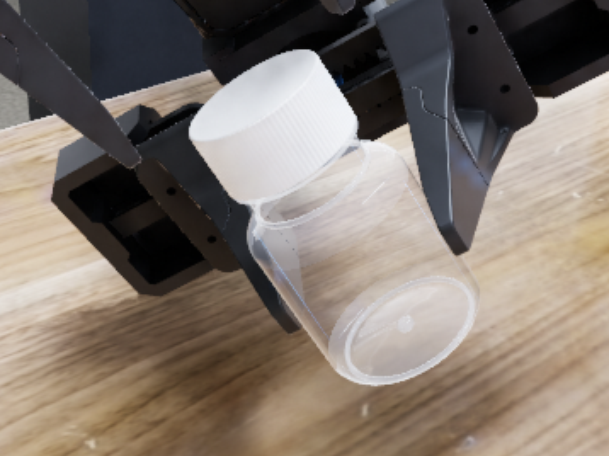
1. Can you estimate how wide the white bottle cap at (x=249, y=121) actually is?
Somewhere near 36mm.
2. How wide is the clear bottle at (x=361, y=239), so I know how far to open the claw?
Maybe 43mm.
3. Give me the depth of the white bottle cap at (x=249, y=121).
Depth: 226mm.
